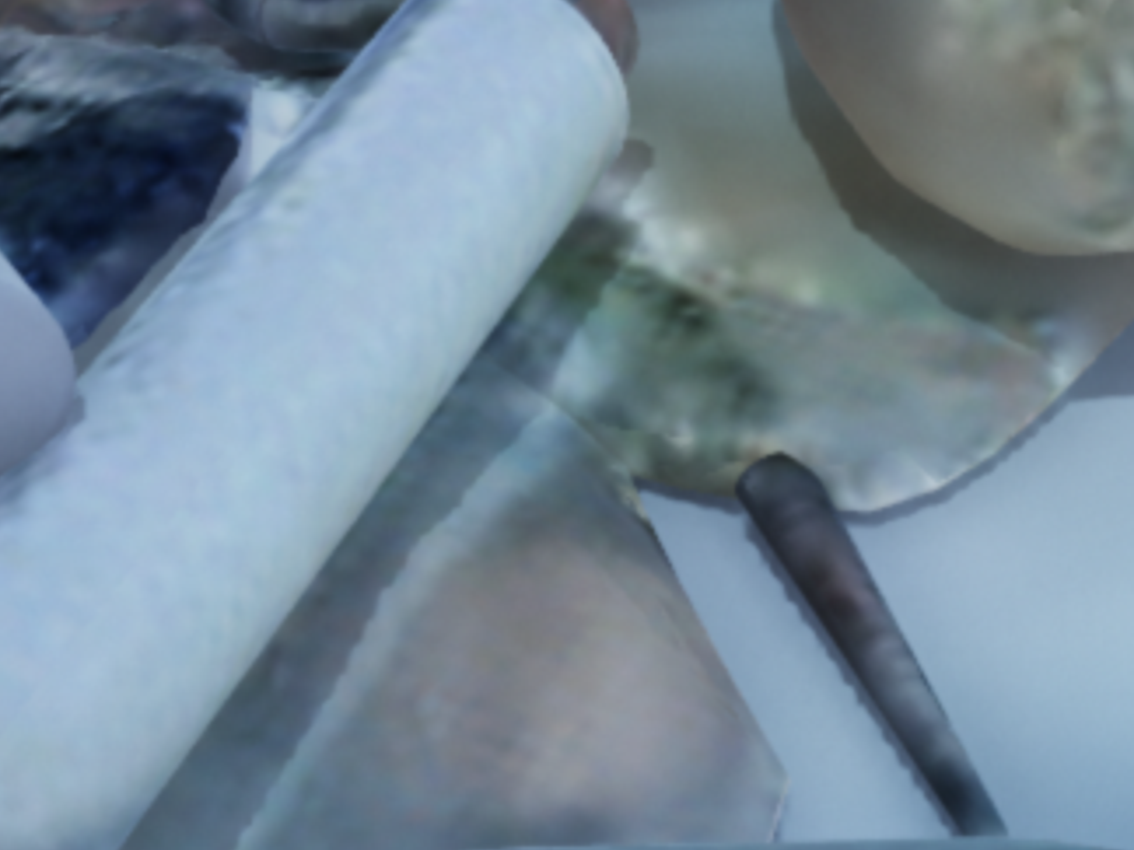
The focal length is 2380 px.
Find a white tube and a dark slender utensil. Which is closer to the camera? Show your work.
White tube: at (201, 466), depth: about 17.0 cm
Dark slender utensil: at (813, 561), depth: about 19.1 cm
Comparison: 17.0 < 19.1
Closer to the camera: white tube
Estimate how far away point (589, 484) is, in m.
0.201
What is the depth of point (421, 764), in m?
0.178
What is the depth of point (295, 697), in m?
0.184
